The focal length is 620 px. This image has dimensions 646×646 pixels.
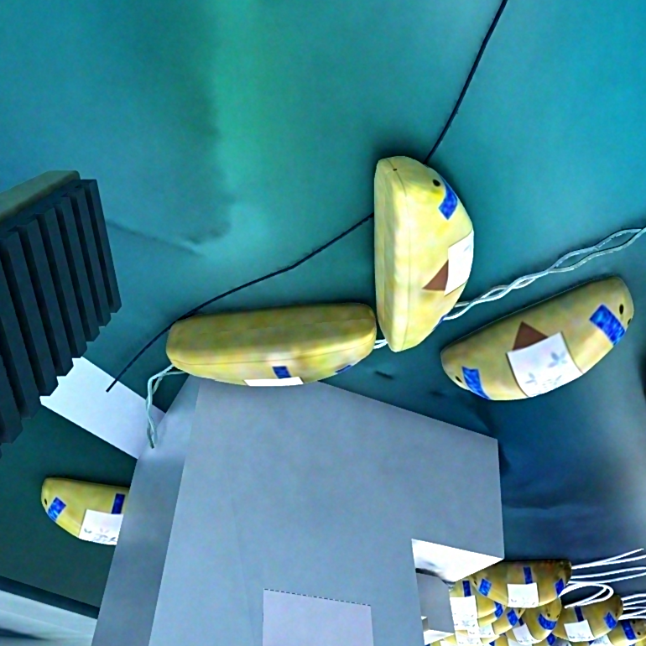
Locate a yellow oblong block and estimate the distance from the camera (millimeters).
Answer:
[492, 581], 538 millimeters

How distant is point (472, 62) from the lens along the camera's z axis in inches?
7.57

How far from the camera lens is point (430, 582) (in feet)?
1.124

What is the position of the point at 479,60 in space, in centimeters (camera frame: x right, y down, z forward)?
(4.9, -8.2, 19.0)

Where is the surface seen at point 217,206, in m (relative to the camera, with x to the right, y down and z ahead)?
(-0.040, -0.045, 0.240)

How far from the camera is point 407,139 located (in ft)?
0.705

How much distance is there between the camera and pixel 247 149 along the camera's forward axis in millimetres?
219

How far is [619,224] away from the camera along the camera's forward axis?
0.801 feet

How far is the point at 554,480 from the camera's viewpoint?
1.397ft

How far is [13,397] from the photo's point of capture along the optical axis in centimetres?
6.6

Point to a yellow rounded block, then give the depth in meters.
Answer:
(241, 336), 0.273 meters

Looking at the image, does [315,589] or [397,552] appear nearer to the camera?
[315,589]

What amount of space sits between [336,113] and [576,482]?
33.5 centimetres

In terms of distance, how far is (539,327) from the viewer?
0.889 ft

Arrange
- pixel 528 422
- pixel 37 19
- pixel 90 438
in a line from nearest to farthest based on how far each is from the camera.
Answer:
1. pixel 37 19
2. pixel 528 422
3. pixel 90 438

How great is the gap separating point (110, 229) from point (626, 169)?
0.653ft

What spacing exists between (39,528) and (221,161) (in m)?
0.403

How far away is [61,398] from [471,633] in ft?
1.551

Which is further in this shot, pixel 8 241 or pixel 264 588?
pixel 264 588
